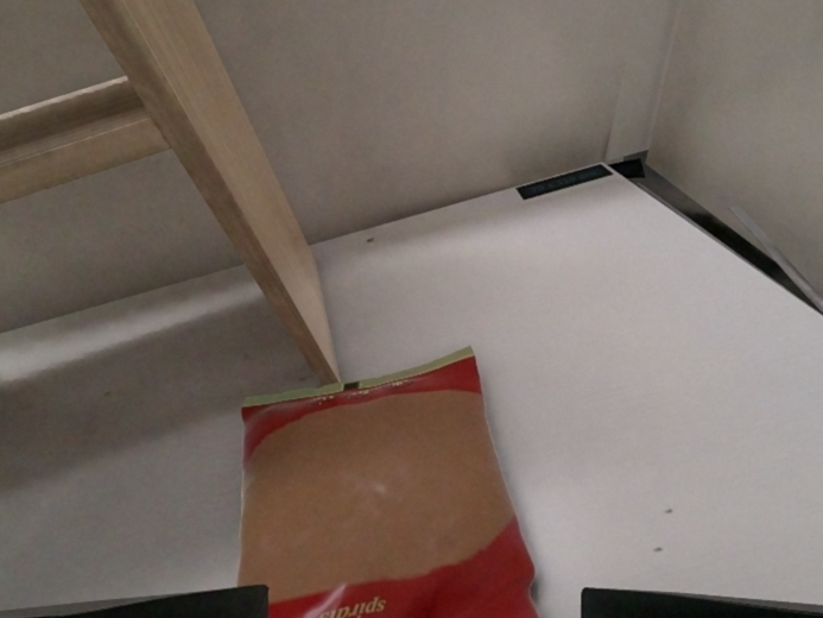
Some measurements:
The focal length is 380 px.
How far ahead, along the approach direction, is the spot at pixel (234, 542) from the gripper fingers? A rough figure will do. -> Around 6 inches.
The spot at pixel (608, 518), the spot at pixel (738, 500): which is nearer to the fingertips? -> The spot at pixel (608, 518).
Which direction and how far sideways to align the fingertips with the spot at pixel (234, 542)? A rough figure will do. -> 4 inches left.
